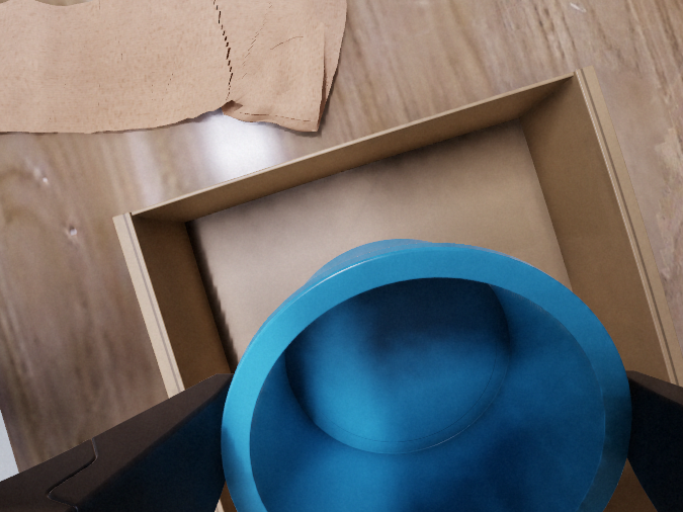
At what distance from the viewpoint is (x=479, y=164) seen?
0.901ft

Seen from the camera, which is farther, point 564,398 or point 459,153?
point 459,153

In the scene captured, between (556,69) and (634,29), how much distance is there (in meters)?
0.05

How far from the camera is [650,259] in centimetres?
20.7

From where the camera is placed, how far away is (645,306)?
0.21m

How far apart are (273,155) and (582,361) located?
0.21 metres

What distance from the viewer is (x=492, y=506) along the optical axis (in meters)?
0.12

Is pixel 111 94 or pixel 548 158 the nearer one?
pixel 548 158

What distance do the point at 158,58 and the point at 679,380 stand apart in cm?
28.9

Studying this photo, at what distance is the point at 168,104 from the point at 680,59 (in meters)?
0.27

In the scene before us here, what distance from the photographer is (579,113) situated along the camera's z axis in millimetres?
216

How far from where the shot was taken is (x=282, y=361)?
128mm

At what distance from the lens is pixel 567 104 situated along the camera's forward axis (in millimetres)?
223

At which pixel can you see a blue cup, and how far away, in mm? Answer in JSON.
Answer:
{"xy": [403, 388], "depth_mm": 135}

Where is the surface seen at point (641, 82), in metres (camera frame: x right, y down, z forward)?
(0.159, -0.092, 0.276)

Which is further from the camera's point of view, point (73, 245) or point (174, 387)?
point (73, 245)

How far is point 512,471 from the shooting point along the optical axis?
118mm

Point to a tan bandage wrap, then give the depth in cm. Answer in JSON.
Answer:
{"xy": [256, 16], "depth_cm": 27.4}

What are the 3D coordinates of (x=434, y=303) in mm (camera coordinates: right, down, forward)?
(23, 12, 129)
